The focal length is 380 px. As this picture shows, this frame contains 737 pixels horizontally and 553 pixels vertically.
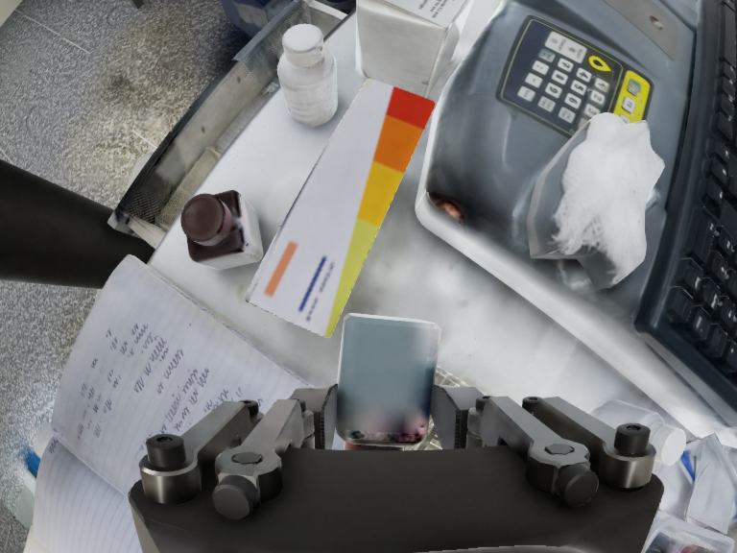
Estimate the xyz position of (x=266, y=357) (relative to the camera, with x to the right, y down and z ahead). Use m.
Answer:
(-0.068, 0.054, 0.245)

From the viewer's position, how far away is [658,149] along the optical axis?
19.4 centimetres

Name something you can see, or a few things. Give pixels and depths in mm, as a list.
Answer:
- white gauze (585,213): 158 mm
- white bottle (300,89): 218 mm

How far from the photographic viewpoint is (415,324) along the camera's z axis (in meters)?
0.149

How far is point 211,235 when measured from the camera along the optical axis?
0.193m

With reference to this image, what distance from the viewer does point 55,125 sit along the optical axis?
3.769 feet

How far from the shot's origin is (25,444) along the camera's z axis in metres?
1.039

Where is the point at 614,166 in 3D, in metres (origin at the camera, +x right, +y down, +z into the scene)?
(0.124, -0.055, 0.160)

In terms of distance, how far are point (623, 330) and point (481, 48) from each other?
209mm

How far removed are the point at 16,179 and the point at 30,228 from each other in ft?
0.180

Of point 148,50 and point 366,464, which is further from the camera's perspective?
point 148,50

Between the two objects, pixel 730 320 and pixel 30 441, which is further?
pixel 30 441

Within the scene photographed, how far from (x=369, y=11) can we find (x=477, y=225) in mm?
150

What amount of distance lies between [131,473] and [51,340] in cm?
134.5

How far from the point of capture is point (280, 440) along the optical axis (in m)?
0.067

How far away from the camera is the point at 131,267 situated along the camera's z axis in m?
0.244

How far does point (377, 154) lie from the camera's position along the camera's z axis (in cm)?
16.9

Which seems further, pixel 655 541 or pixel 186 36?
pixel 186 36
